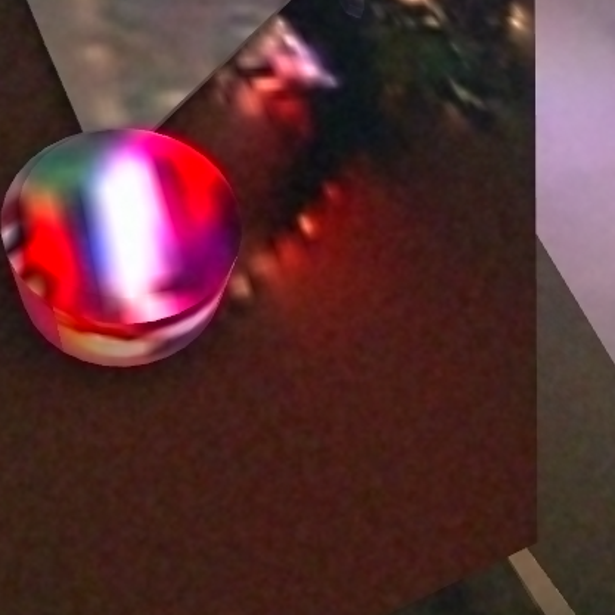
- the shiny short cylinder at pixel (168,224) z distance from camera: 0.098 metres
- estimated depth of pixel (47,183): 0.094 metres
- pixel (89,308) distance from lens: 0.089 metres
- depth at pixel (8,224): 0.091 metres
- pixel (137,242) distance from the shiny short cylinder at pixel (168,224): 0.007 metres
- depth of pixel (137,242): 0.095 metres
